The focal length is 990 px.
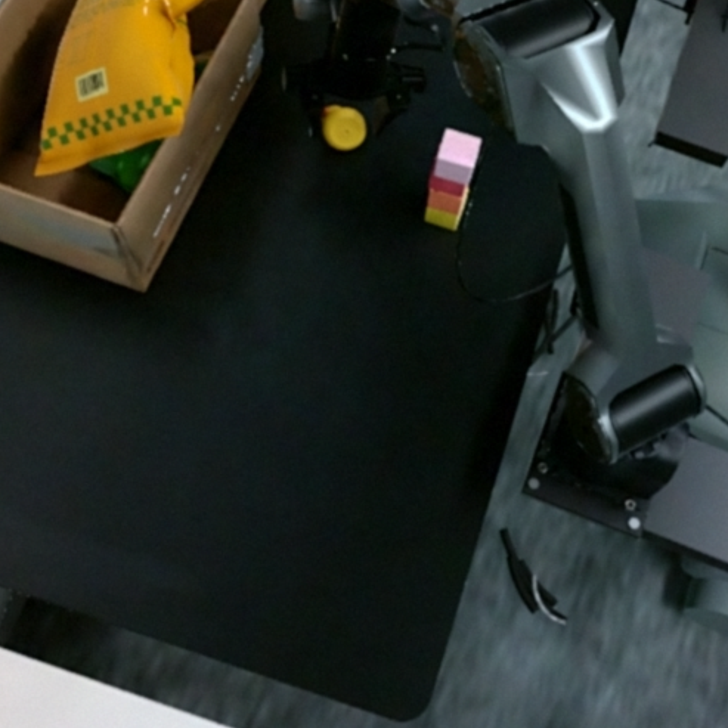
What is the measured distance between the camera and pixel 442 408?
38.80 inches

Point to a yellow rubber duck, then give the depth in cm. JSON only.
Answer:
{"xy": [343, 126], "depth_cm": 106.0}

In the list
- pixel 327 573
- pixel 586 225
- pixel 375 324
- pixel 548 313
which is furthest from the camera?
pixel 548 313

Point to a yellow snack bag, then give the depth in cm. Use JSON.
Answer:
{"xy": [96, 67], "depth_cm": 87.7}

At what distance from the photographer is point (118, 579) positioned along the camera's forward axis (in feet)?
3.026

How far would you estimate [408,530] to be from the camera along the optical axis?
0.943 metres

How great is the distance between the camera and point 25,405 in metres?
0.976

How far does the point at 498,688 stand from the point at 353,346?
33.16 inches

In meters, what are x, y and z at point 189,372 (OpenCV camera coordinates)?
(-0.170, 0.008, 0.991)

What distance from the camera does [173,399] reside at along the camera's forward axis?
98.1cm

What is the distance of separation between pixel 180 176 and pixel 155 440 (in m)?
0.256

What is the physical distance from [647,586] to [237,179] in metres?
1.037

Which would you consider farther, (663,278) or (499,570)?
(499,570)

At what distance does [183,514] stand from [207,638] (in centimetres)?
11.3

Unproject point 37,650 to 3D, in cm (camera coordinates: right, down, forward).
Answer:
(-50.4, 44.2, 162.1)

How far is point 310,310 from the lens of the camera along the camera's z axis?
101.8 cm

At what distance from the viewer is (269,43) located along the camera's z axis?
3.712 feet

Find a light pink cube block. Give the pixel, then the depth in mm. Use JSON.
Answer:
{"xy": [459, 167], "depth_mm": 933}

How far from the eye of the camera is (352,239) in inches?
41.22

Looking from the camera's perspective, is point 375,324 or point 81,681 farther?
point 375,324
